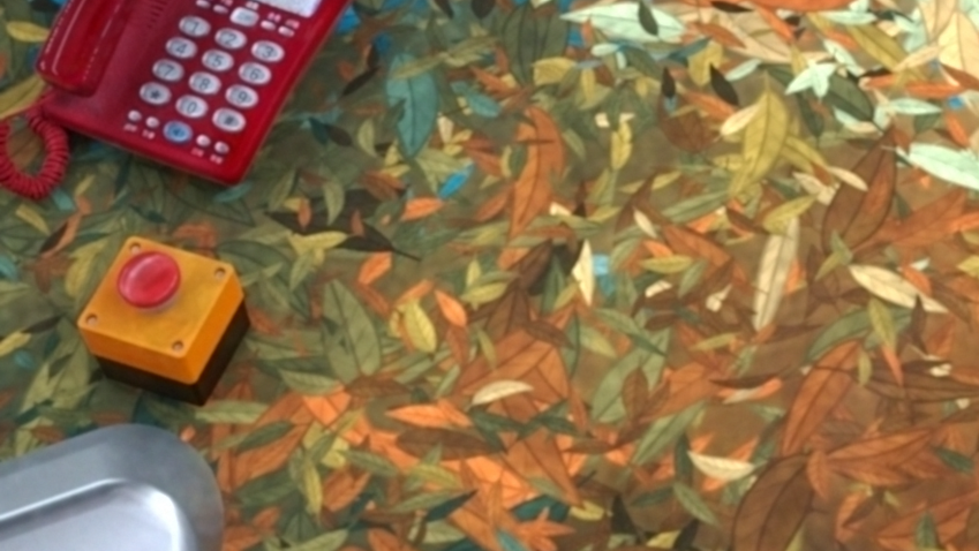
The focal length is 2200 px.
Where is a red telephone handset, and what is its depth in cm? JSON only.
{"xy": [96, 19], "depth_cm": 148.1}
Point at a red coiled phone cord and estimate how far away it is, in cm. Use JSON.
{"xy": [54, 176], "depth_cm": 149.8}
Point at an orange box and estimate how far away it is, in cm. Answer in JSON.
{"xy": [191, 311], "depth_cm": 135.5}
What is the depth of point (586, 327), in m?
1.400
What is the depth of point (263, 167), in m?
1.504
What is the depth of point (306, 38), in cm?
151.1
